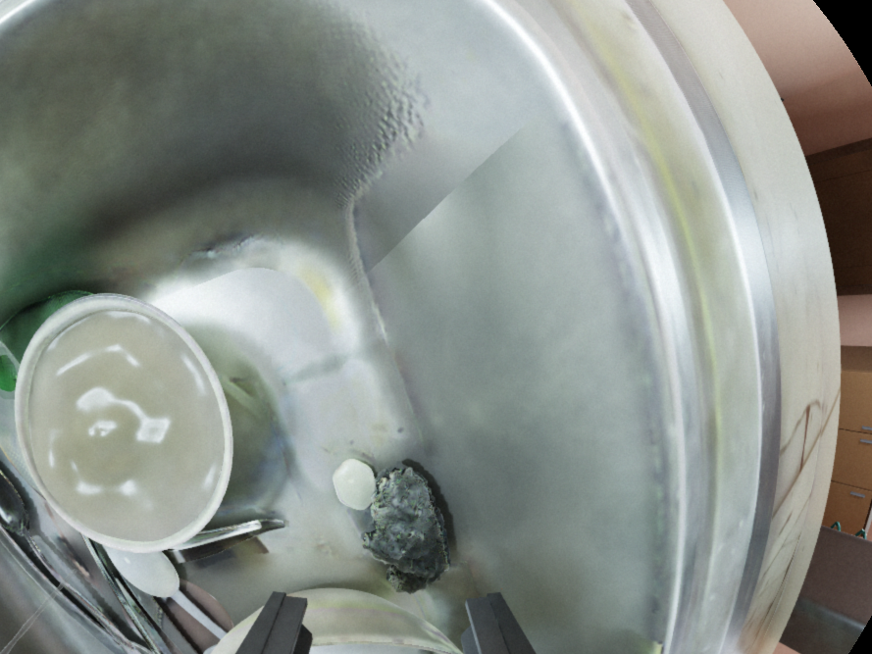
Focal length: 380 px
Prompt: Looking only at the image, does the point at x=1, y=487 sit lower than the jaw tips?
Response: No.

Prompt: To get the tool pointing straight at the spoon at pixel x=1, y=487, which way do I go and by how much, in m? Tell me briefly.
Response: I'd say 0.258 metres to the left and 0.001 metres up.

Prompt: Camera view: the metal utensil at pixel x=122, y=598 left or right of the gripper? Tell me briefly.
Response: Should be left.

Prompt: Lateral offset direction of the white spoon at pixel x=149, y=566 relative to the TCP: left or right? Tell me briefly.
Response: From what I can see, left.

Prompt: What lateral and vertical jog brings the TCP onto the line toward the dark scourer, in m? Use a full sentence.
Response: 0.006 metres to the right and 0.005 metres up should do it.

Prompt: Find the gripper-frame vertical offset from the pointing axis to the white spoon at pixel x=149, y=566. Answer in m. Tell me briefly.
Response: Move the gripper 0.030 metres down.

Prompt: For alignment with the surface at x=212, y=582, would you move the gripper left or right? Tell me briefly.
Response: The answer is left.

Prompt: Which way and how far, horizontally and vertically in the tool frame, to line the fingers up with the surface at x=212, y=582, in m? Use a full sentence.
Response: The gripper should go 0.105 metres to the left and 0.049 metres down.

